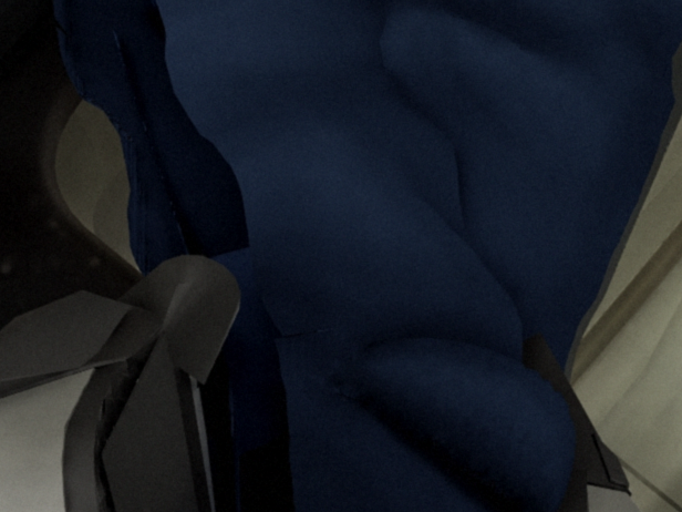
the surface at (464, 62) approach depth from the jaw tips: 30 mm
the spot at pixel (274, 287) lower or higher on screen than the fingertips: higher
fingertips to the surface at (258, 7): 50 mm
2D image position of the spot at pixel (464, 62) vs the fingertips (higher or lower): higher
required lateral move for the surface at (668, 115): right
